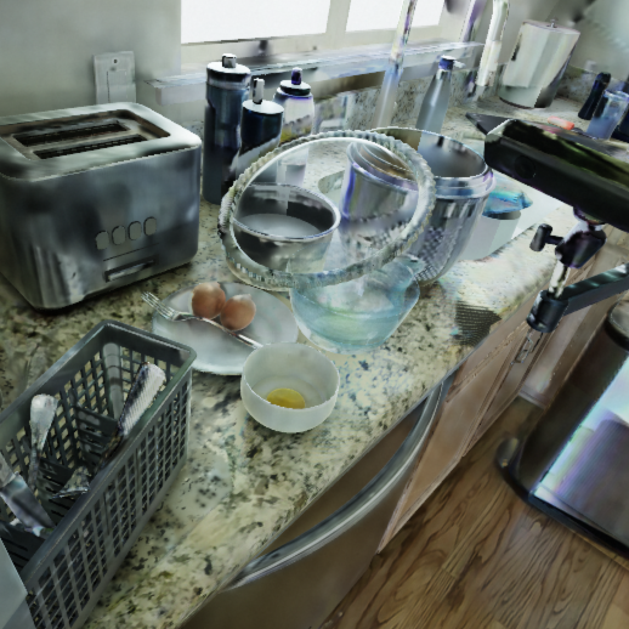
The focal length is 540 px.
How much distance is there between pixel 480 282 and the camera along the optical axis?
3.054ft

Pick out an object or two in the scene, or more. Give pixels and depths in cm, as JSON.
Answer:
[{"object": "egg shell", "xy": [199, 300], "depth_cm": 69.2}, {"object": "glass pie dish", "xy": [355, 200], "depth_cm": 68.5}, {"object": "gray toaster", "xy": [131, 174], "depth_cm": 65.9}, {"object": "small white bowl", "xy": [282, 373], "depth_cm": 65.2}]

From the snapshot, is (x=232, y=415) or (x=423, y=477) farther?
(x=423, y=477)

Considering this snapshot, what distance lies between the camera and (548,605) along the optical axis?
57.36 inches

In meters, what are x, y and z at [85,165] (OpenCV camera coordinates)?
(-0.259, -0.168, 0.612)

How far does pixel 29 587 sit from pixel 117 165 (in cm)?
47.5

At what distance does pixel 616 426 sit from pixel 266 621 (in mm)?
1125

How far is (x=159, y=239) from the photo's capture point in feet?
2.440

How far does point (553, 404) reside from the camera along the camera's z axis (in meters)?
1.605

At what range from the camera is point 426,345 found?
0.768 metres

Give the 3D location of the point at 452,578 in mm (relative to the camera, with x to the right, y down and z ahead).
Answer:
(376, 721, 1470)

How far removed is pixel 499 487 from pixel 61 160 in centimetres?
161.4

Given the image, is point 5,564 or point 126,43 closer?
point 5,564

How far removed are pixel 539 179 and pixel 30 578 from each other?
0.469 meters

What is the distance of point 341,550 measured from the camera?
0.950 metres

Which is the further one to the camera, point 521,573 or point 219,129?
point 521,573

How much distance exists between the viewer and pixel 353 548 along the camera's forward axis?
3.379ft

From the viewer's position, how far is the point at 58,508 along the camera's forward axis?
449 mm
